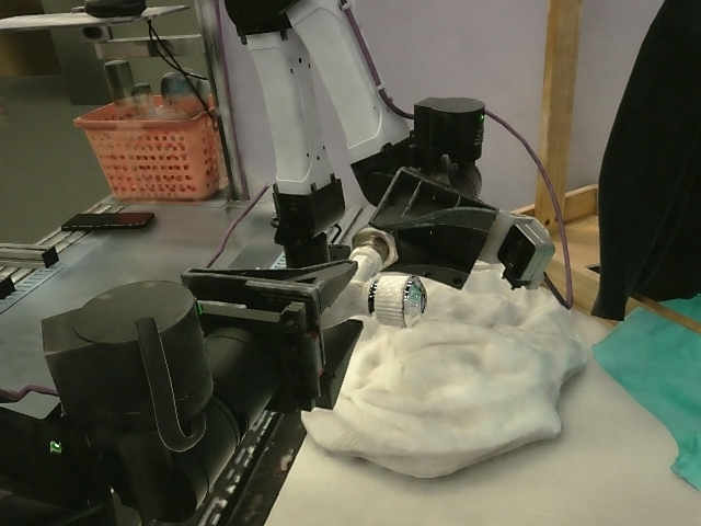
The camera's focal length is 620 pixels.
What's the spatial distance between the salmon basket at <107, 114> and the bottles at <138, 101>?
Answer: That's roughly 9.7 centimeters.
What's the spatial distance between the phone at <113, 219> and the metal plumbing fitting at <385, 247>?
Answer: That's roughly 78.9 centimeters.
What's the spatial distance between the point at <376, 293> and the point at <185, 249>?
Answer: That's roughly 66.2 centimeters.
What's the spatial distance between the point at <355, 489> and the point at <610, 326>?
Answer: That's roughly 38.3 centimeters.
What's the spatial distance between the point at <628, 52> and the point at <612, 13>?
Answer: That's roughly 6.1 centimeters.
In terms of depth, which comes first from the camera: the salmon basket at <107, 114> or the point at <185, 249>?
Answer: The closer one is the point at <185, 249>.
